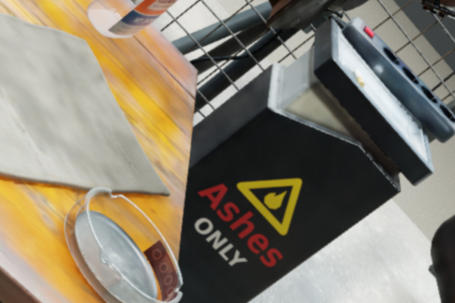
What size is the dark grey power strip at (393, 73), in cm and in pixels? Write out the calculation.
True size: about 26.1 cm
Opposite edges: (340, 18), (453, 135)
Size in pixels = sqrt((453 - 340)^2 + (135 - 18)^2) = 163 px
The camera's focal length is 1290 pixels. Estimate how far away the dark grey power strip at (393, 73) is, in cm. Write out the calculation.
Distance = focal length * true size / size in pixels = 1290 * 26.1 / 163 = 206.6 cm
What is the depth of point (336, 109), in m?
1.93
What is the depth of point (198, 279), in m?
2.05
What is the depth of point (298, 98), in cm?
192.5
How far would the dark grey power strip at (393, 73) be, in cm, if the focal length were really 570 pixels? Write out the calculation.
Distance = focal length * true size / size in pixels = 570 * 26.1 / 163 = 91.3 cm
